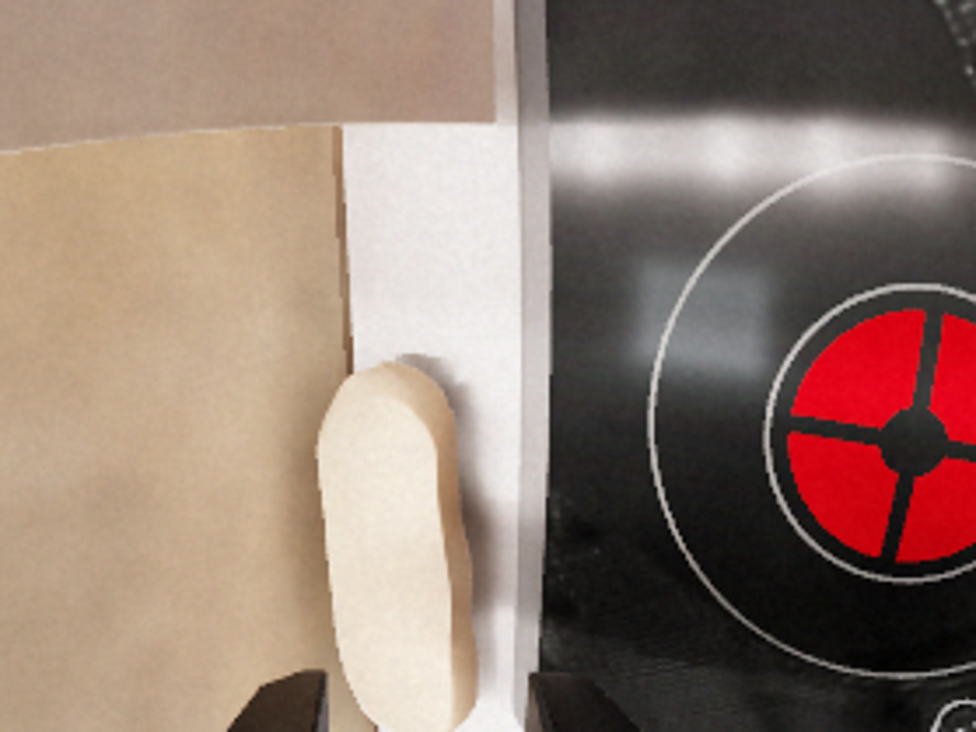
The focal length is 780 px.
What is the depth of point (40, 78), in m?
0.064
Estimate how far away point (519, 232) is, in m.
0.156
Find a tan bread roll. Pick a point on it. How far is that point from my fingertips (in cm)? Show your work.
Where the fingertips would meet: pixel (428, 722), depth: about 13.5 cm
Tan bread roll: pixel (379, 457), depth: about 16.6 cm
Forward = object depth - fingertip depth = 16.6 - 13.5 = 3.1 cm
Right of the fingertips: about -1.0 cm
Down from the fingertips: about -4.7 cm
Total distance = sqrt(forward^2 + right^2 + down^2) = sqrt(3.1^2 + (-1.0)^2 + (-4.7)^2) = 5.7 cm
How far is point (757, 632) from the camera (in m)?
0.157
